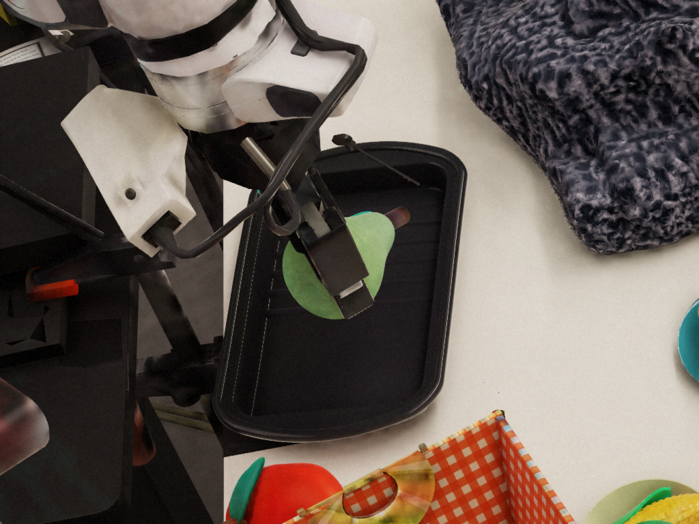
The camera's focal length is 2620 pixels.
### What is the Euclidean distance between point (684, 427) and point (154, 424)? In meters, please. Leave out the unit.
0.61

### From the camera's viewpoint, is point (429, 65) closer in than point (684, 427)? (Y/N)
N.

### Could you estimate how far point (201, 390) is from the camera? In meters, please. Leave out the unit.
1.86

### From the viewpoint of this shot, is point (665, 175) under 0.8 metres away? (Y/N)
N.

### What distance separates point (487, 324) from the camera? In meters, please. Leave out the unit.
1.71

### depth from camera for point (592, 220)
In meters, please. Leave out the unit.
1.69

